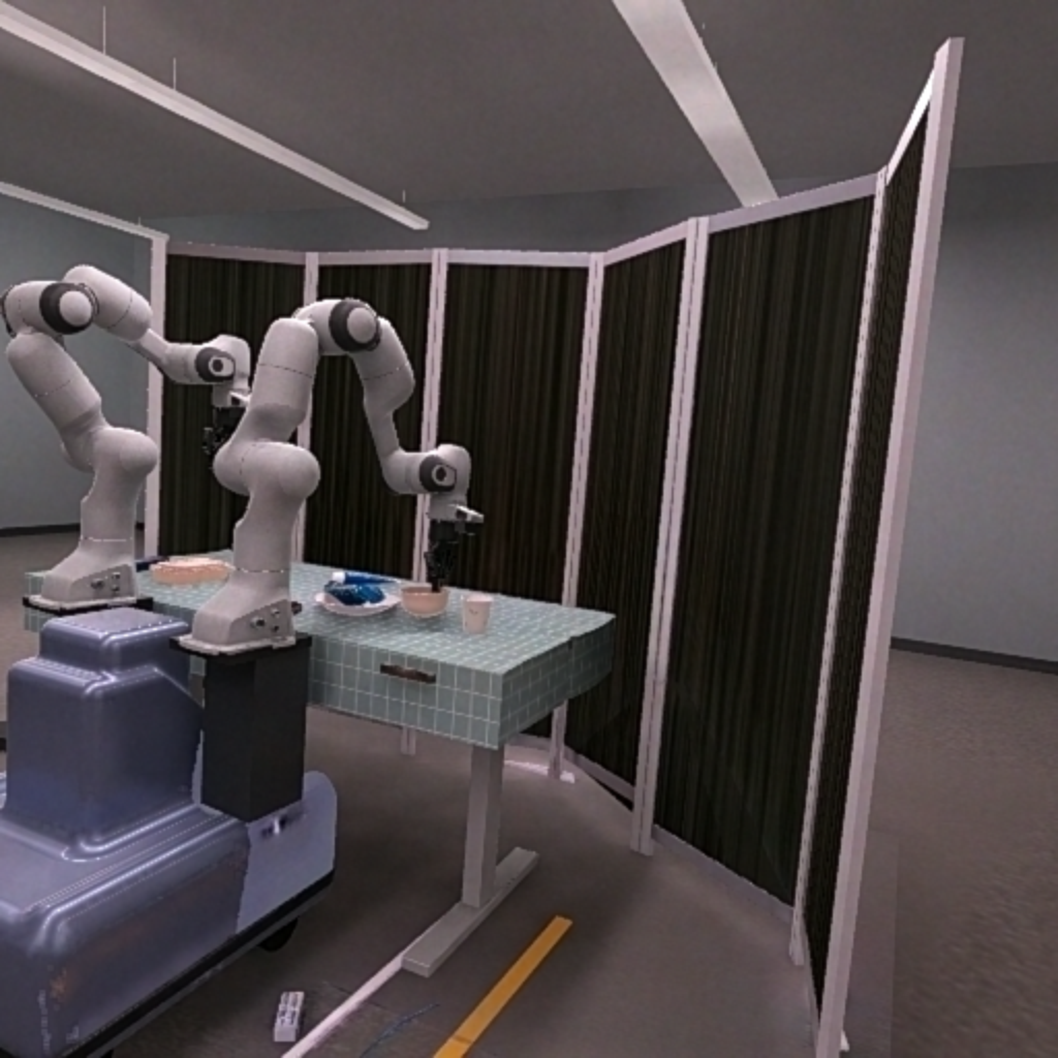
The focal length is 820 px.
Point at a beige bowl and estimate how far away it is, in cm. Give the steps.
Position in the image: (420, 604)
Edge pixels: (400, 601), (448, 601)
Span in the image = 448 - 400 = 48 px
Actual span ~ 10.8 cm
Depth = focal length * actual span / span in the image = 820 * 10.8 / 48 = 184.5 cm
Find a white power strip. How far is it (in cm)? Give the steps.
Position in the image: (294, 1009)
Edge pixels: (284, 1041), (293, 992)
Span in the image = sqrt((293 - 284)**2 + (1041 - 992)**2) = 50 px
Actual span ~ 9.6 cm
Depth = focal length * actual span / span in the image = 820 * 9.6 / 50 = 157.4 cm
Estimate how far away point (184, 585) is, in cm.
214.5
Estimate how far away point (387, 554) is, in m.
2.978
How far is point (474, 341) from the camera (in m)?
2.811
